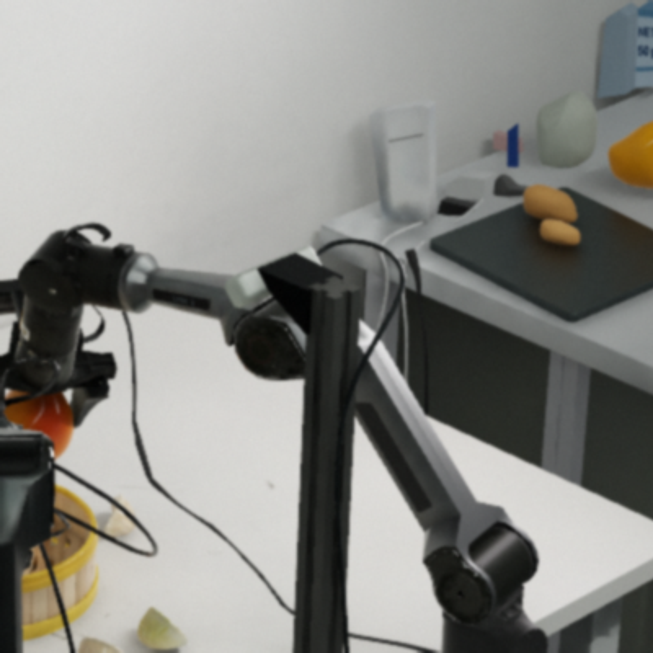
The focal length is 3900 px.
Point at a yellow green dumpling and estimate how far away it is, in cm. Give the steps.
Location: (159, 635)
Endpoints: (142, 617), (172, 648)
Size in the image = sqrt((172 - 142)^2 + (648 - 617)^2) = 43 px
True size: about 4.3 cm
Depth = focal length * true size / size in the image = 3900 * 4.3 / 43 = 390.0 cm
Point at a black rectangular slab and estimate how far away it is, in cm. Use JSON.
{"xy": [501, 239], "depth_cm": 453.5}
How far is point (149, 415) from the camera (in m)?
4.059
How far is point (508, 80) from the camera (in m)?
4.793
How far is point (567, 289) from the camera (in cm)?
442.4
